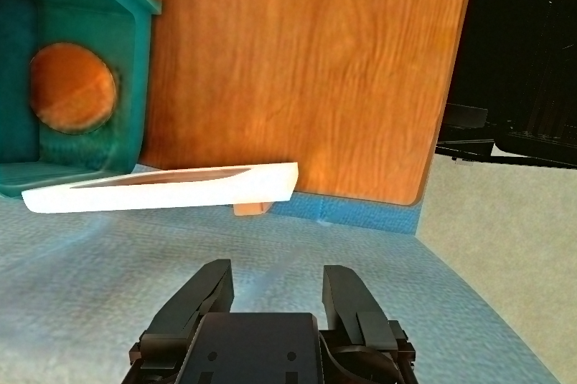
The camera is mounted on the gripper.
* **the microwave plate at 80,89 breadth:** 7.9 cm
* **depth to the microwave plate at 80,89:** 23.8 cm
